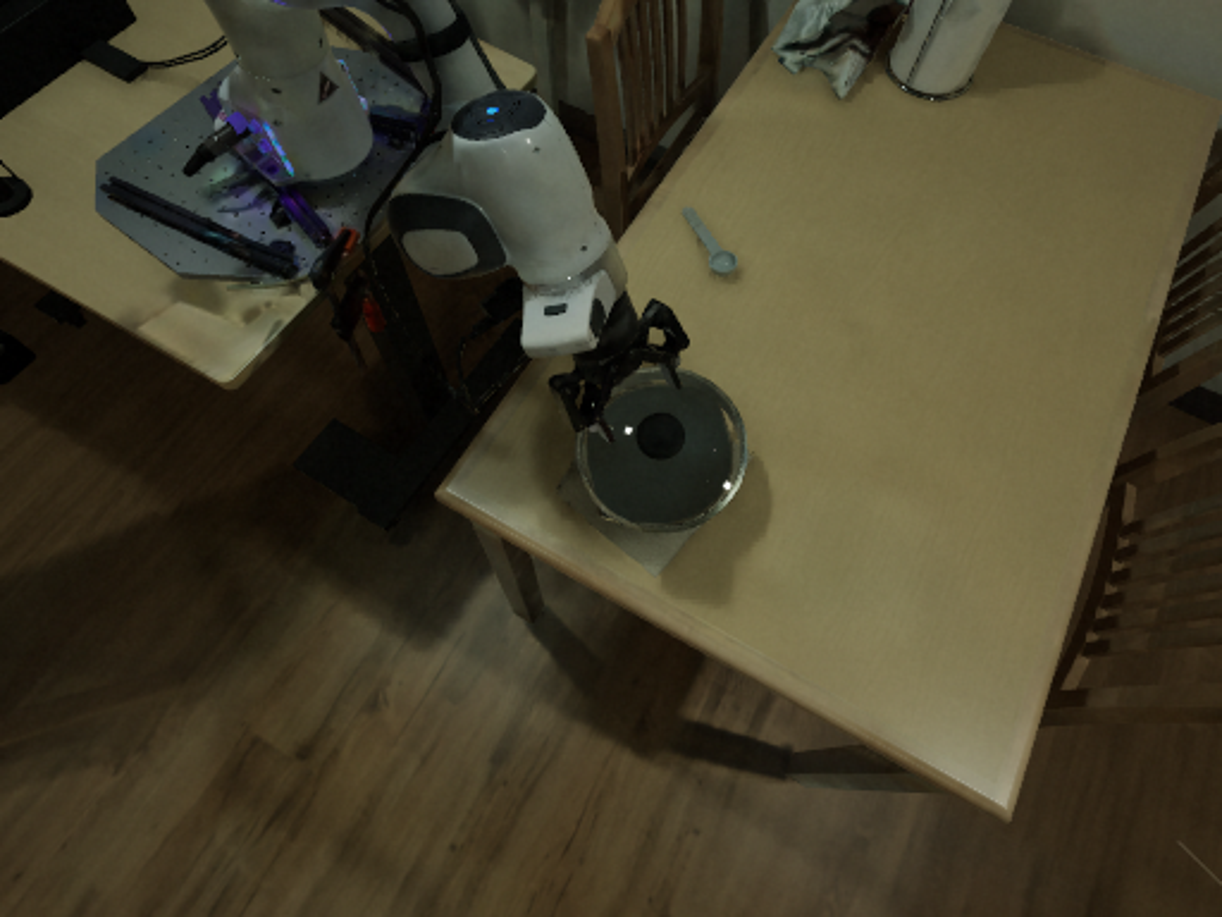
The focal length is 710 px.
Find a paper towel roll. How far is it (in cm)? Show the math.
Location: (960, 58)
Opposite edges: (907, 17), (982, 54)
Size in the image = √((982 - 907)² + (54 - 17)²) = 84 px
Actual size ≈ 13.7 cm
Distance = focal length · actual size / size in the image = 710 · 13.7 / 84 = 115.8 cm
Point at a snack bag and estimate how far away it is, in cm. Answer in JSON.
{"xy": [815, 22], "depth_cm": 120.2}
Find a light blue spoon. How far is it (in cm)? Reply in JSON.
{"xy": [724, 259], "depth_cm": 106.5}
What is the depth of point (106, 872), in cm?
138.9
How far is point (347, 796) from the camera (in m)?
1.45
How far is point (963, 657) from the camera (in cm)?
83.9
